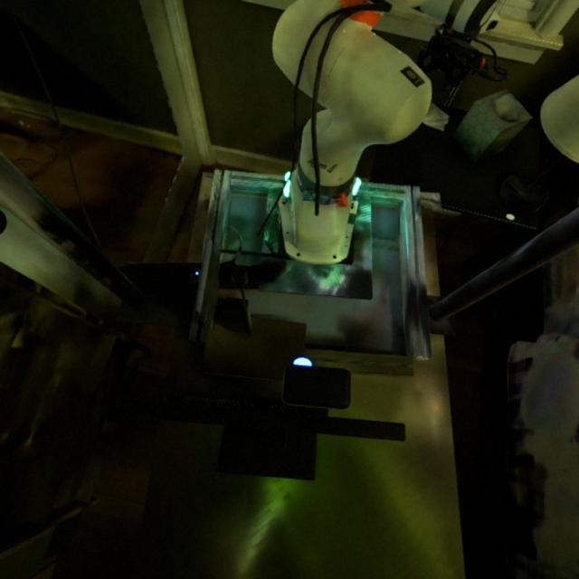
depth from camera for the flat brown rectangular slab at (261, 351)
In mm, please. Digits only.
729
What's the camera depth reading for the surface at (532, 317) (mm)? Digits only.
1137
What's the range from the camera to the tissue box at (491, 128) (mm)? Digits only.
951
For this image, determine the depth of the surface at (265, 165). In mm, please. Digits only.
1747
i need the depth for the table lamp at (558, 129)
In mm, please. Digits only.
767
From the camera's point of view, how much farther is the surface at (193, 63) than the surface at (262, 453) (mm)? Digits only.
583
